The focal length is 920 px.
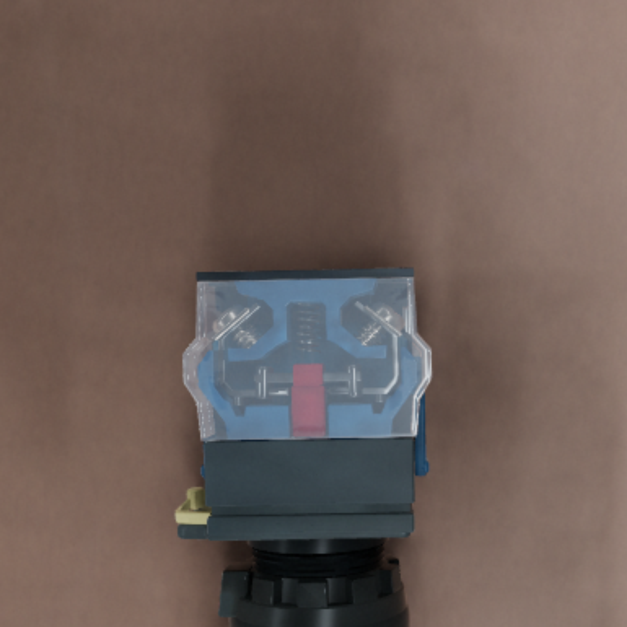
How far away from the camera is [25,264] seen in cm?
17.0

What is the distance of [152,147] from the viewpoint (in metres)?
0.167

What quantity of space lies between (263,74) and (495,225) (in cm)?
4.8

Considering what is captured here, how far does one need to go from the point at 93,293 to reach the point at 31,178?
23 mm

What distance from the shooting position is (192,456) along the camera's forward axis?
6.63 inches

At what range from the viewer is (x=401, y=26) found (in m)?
0.164

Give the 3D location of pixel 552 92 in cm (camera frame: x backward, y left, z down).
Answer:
(-16.2, -4.2, -3.8)

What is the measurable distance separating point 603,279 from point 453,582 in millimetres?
61

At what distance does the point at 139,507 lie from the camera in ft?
0.556

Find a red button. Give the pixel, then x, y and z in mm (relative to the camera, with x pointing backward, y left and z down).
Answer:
(334, 622), at (-134, -3, 46)

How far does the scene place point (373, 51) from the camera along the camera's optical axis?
0.164 meters

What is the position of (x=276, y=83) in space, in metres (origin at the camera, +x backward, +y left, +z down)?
(-0.165, 0.006, -0.040)

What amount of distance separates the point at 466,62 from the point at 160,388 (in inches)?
3.11

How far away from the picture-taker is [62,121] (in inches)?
6.64

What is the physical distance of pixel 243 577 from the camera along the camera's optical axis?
143 millimetres
